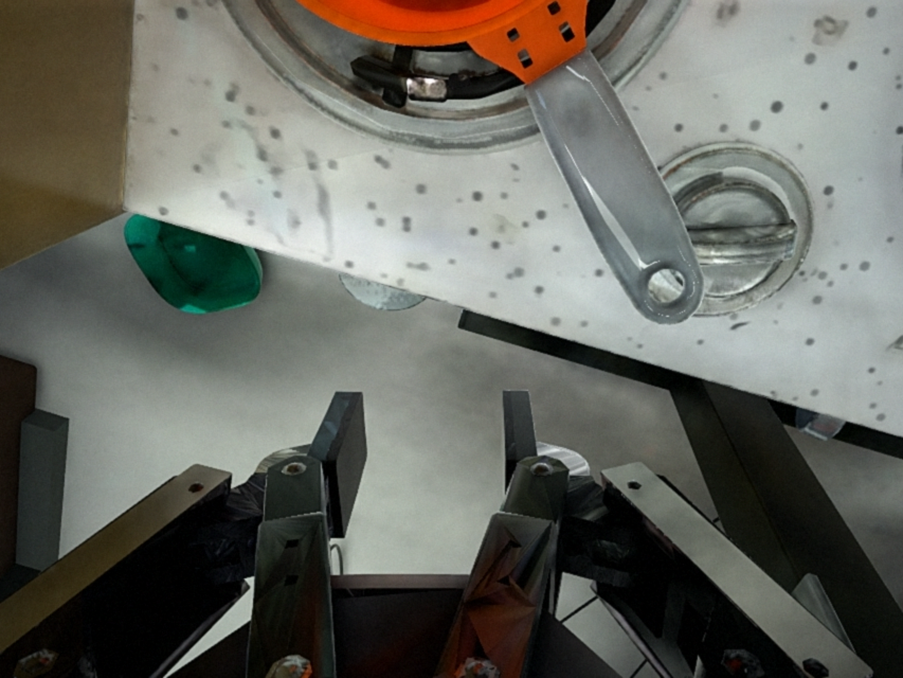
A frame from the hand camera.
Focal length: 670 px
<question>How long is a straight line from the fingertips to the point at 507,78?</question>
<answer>93 mm</answer>
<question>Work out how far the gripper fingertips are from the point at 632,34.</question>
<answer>114 mm</answer>
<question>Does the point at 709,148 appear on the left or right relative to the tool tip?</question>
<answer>right</answer>
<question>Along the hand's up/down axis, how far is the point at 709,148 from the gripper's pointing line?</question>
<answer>71 mm up</answer>
